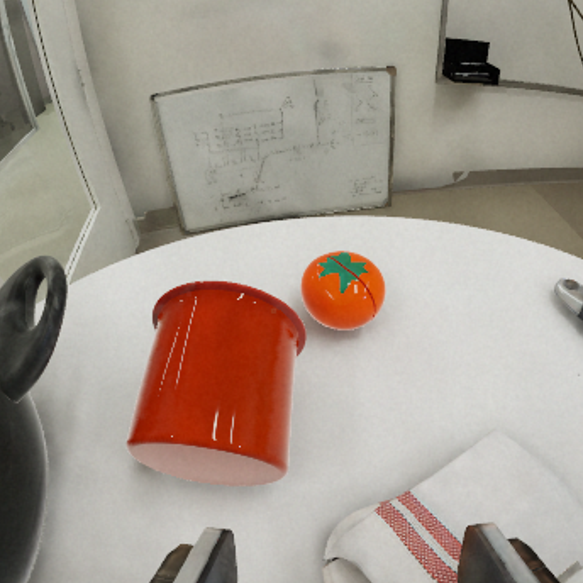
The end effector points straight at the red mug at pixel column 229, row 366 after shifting 5 cm to the left and 3 cm up.
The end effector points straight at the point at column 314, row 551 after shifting 1 cm to the left and 7 cm down.
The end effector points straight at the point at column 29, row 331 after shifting 14 cm to the left and 5 cm up.
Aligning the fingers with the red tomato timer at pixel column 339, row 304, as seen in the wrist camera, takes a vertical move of 6 cm up.
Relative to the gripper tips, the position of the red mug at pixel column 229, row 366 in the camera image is higher.
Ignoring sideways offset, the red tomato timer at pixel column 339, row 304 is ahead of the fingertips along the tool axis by 16 cm.
